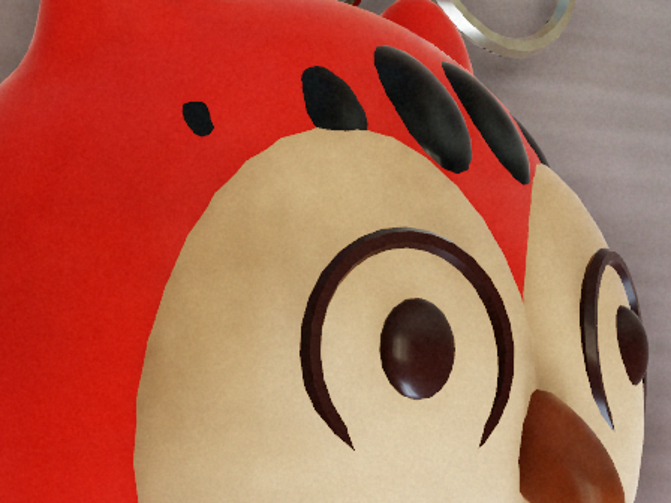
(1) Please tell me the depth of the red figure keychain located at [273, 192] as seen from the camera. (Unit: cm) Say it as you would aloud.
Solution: Five centimetres
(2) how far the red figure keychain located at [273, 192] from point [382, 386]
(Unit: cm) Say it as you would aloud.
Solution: One centimetre
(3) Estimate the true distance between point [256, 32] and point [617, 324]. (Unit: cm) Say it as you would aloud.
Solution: Three centimetres
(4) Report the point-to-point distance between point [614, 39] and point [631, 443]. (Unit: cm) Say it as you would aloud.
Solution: Five centimetres
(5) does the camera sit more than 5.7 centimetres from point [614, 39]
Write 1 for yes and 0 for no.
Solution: 1
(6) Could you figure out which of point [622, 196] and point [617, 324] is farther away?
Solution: Point [622, 196]
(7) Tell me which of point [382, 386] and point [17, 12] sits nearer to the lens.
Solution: Point [382, 386]
